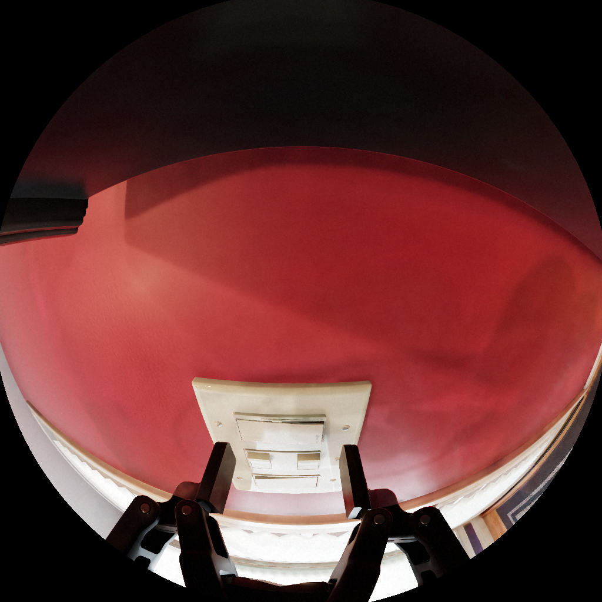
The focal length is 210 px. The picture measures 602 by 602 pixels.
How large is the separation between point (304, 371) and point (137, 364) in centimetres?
13.5

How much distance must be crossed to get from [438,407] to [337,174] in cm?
19.7

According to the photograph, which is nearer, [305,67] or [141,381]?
[305,67]

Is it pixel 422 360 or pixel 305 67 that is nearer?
pixel 305 67

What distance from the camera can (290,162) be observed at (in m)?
0.097

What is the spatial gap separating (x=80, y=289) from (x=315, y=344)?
20.5 cm

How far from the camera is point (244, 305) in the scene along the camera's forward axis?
0.118m

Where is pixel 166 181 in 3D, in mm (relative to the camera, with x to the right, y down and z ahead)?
(-82, -73, 97)

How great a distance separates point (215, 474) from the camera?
0.218 ft

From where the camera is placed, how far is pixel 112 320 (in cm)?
12.1

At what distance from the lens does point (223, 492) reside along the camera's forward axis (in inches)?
2.64

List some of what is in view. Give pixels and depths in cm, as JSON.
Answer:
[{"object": "light switch", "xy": [290, 481], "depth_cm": 15.7}, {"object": "switch plate", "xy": [249, 404], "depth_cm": 12.9}]

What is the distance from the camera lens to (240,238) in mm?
108

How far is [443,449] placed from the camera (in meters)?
0.166

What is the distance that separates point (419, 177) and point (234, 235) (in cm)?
11.3

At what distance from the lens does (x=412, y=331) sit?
123 millimetres

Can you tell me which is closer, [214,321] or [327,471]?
[214,321]

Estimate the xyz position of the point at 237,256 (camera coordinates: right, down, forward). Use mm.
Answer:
(-34, -24, 111)
